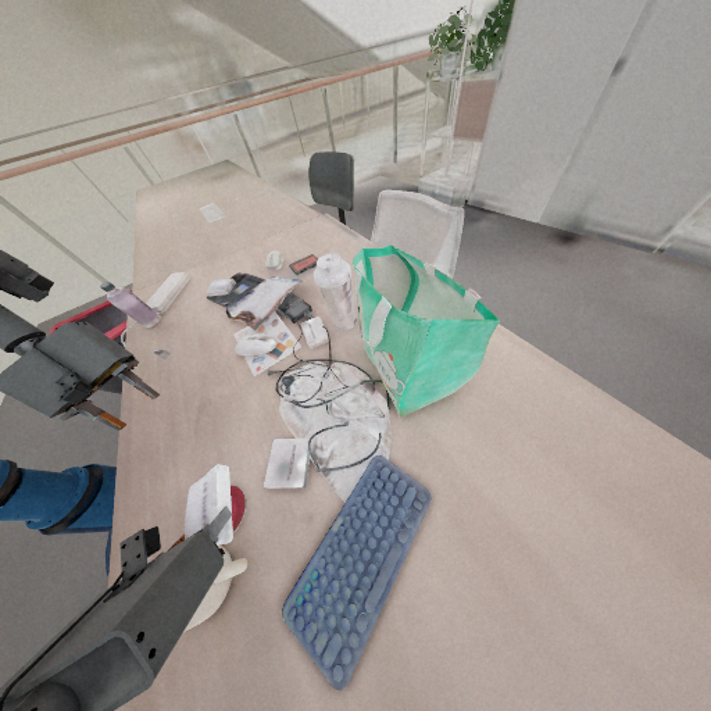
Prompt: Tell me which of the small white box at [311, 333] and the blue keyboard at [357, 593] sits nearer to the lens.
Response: the blue keyboard

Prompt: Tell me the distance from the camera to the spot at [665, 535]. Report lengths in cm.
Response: approx. 32 cm

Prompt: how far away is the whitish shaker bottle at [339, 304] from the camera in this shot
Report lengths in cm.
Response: approx. 57 cm

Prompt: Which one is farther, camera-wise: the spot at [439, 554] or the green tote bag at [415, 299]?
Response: the green tote bag at [415, 299]

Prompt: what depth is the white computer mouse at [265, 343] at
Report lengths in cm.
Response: approx. 63 cm

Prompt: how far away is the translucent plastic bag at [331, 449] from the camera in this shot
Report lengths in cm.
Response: approx. 46 cm

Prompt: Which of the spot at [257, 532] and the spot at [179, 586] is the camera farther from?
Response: the spot at [257, 532]

